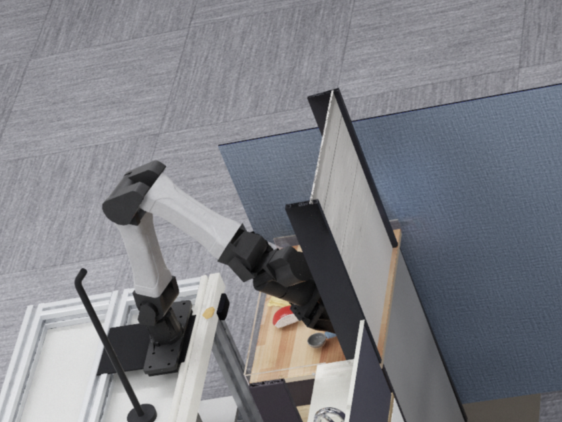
From the lens, point 78,411 is about 4.65 m away.
The real-world distance between point 78,411 and point 199,258 is approximately 1.17 m.
From the lens, point 199,258 is about 5.77 m away.
The 3D distance between point 422,85 and point 192,144 comes to 0.64 m.
In this photo, of point 41,205 and point 432,358, the more distant one is point 41,205.
The camera is separated from point 88,263 by 5.90 m.
Along the camera's viewing axis, point 422,85 is 6.05 m out.
Looking through the camera, point 192,144 is about 6.18 m away.
